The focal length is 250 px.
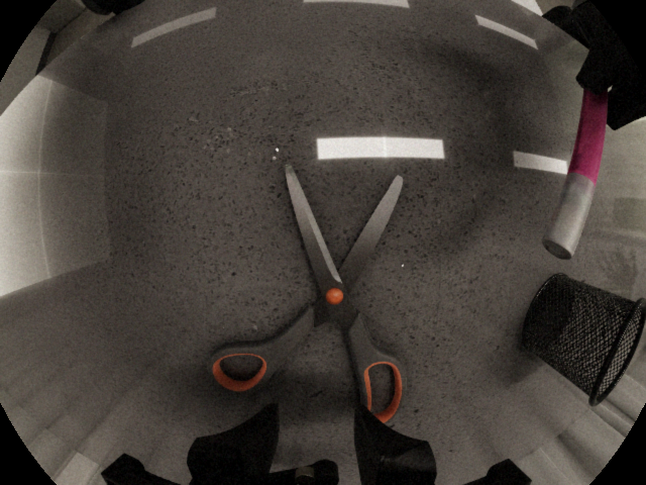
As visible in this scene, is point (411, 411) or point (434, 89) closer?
point (434, 89)

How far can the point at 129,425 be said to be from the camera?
0.554 ft

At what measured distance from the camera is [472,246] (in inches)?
5.81

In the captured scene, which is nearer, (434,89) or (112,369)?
(434,89)

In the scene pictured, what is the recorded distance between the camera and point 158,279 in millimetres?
144

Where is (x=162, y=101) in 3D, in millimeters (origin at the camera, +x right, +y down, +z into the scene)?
(-111, -97, 126)

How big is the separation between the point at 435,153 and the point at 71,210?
288 millimetres

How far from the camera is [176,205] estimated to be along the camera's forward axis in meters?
0.138

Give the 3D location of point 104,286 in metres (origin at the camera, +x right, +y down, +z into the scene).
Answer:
(-0.177, 0.036, 0.144)

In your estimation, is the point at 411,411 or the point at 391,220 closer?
the point at 391,220

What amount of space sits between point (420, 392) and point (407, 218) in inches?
5.50

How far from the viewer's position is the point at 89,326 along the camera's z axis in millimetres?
149

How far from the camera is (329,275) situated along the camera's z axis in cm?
14.0

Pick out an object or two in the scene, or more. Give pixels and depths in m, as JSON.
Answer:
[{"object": "black mesh bin", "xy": [538, 306], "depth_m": 0.153}, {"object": "pink pen", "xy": [588, 167], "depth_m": 0.056}]

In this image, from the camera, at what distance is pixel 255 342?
146 mm

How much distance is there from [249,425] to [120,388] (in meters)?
0.192

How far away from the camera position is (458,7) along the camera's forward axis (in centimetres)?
11.8

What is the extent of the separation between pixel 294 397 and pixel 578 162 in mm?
221
